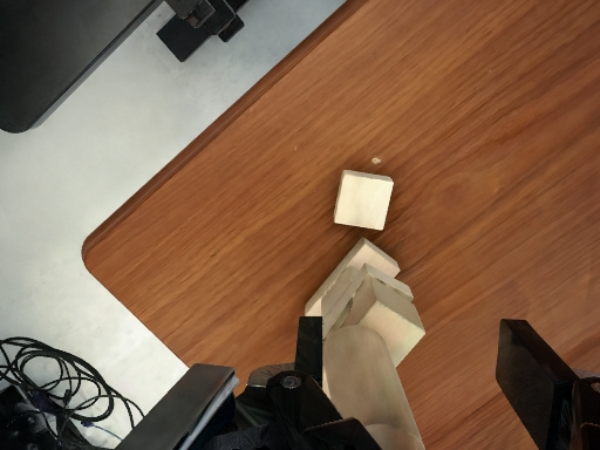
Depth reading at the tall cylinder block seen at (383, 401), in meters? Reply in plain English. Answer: It's about 0.195 m away.
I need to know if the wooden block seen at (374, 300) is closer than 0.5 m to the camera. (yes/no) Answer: Yes
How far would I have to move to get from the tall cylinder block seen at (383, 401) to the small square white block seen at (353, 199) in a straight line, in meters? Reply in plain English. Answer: Roughly 0.129 m.
